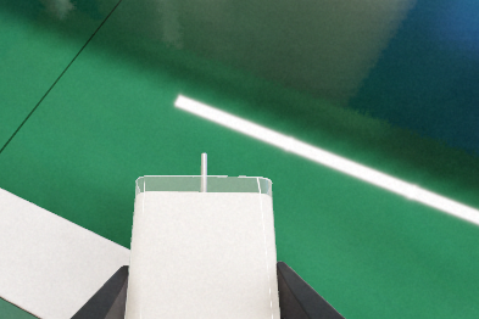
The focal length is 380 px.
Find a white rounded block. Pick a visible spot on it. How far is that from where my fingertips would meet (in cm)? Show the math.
Where the fingertips would meet: at (202, 281), depth: about 11.0 cm
White rounded block: at (204, 269), depth: about 9.9 cm
Ahead = object depth - fingertip depth = 9.9 - 11.0 = -1.1 cm
Right of the fingertips: about 0.0 cm
Down from the fingertips: about -0.6 cm
Distance = sqrt(ahead^2 + right^2 + down^2) = sqrt((-1.1)^2 + 0.0^2 + (-0.6)^2) = 1.3 cm
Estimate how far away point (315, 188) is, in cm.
18.9
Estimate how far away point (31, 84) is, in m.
0.215
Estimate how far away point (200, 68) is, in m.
0.221
